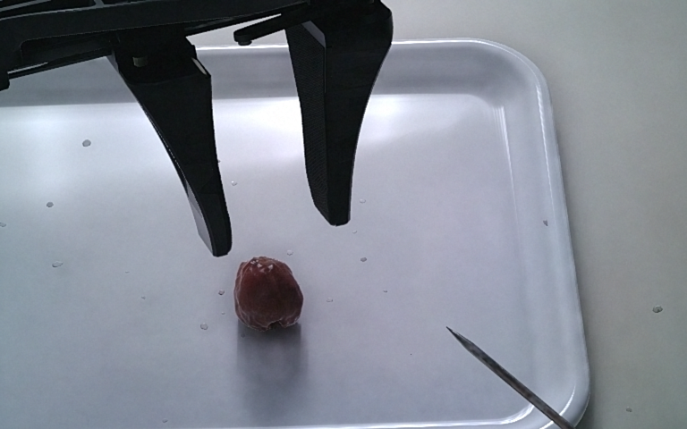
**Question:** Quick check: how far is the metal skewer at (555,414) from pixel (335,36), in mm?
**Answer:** 150

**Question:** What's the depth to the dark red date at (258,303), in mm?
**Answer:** 767

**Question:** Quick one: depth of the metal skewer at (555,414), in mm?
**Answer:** 618

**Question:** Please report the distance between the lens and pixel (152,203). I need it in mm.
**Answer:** 827

